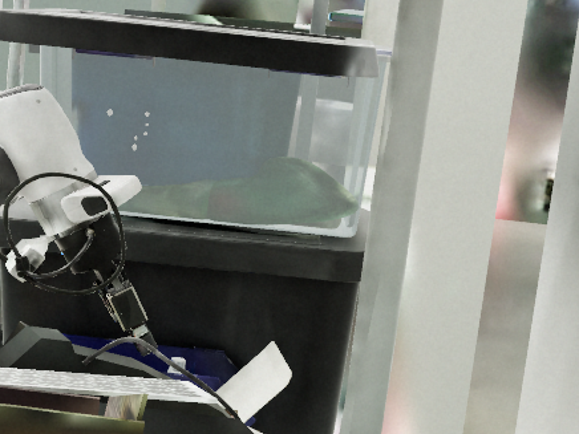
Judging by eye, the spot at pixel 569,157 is 2.40 m from the camera.
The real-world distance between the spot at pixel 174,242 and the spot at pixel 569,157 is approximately 1.08 m.
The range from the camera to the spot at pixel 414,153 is 0.69 m.
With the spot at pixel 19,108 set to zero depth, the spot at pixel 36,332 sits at -0.29 m.
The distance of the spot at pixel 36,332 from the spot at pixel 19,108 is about 0.38 m.
